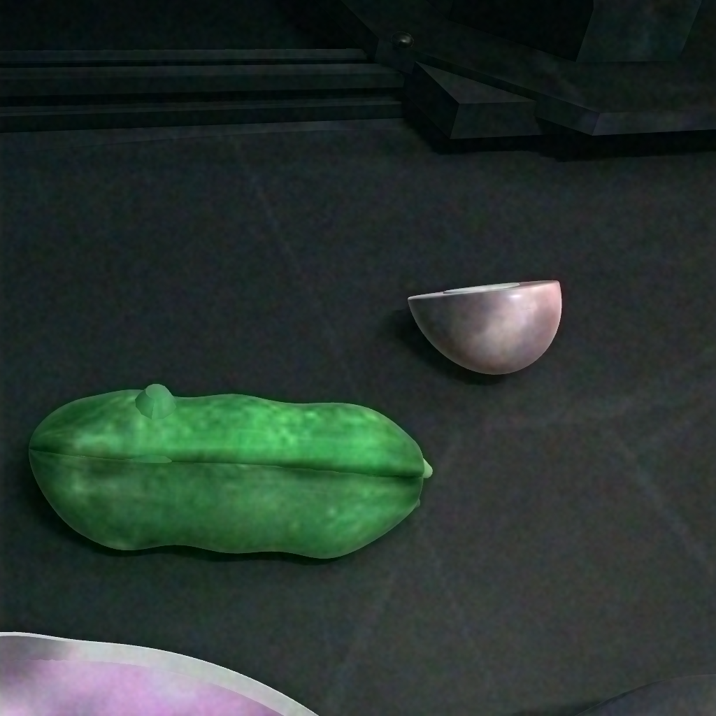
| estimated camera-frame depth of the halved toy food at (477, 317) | 31 cm |
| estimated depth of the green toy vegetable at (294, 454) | 25 cm |
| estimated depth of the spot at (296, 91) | 43 cm |
